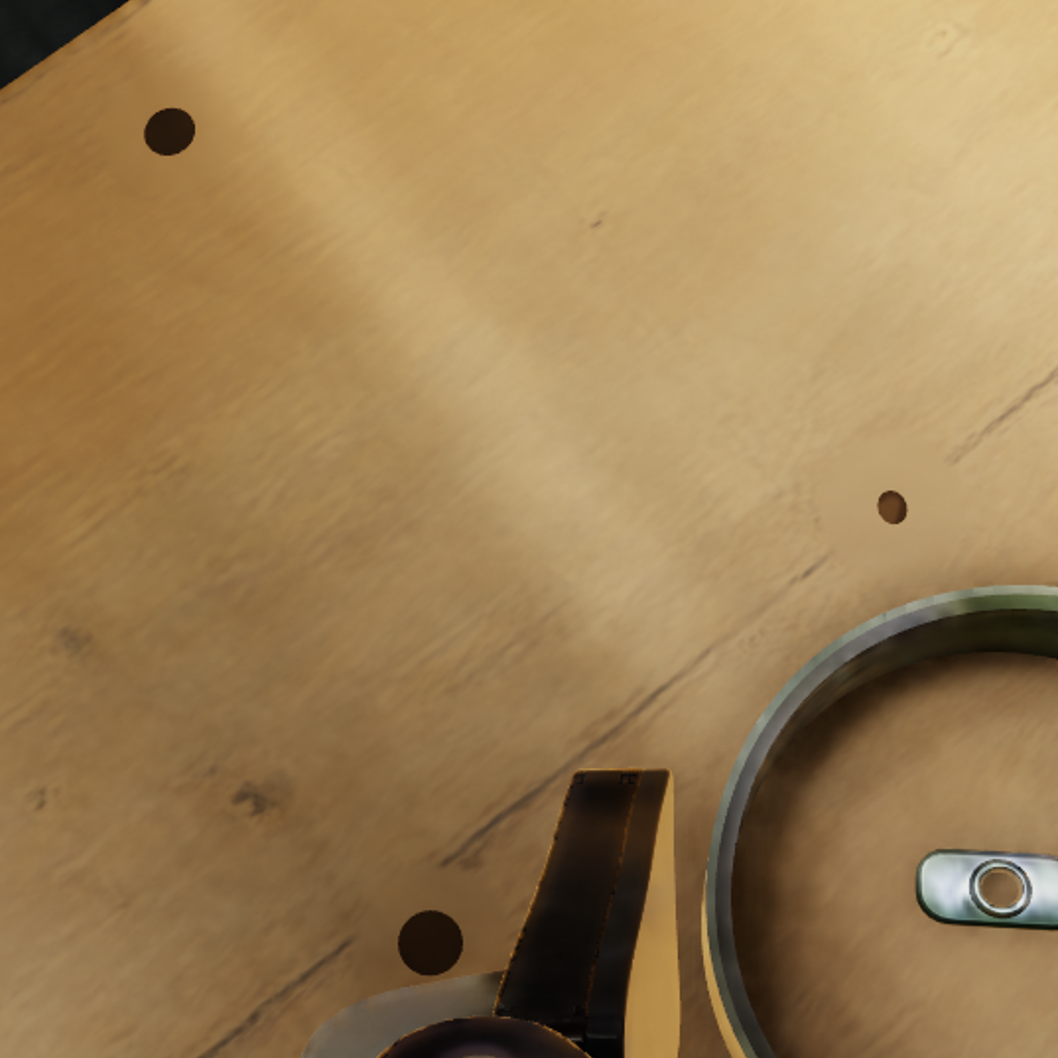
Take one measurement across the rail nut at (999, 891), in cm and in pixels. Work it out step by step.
True size ≈ 1.0 cm
Opposite edges: (998, 927), (1002, 851)
Size in pixels = √((1002 - 998)² + (927 - 851)²) = 76 px
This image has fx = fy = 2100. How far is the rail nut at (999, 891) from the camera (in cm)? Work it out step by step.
Depth = focal length × true size / size in pixels = 2100 × 1.0 / 76 = 27.6 cm
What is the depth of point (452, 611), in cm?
30.8
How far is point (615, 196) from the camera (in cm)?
32.7
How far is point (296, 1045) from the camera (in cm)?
29.1
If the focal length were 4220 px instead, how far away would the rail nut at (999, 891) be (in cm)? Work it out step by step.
Depth = focal length × true size / size in pixels = 4220 × 1.0 / 76 = 55.5 cm
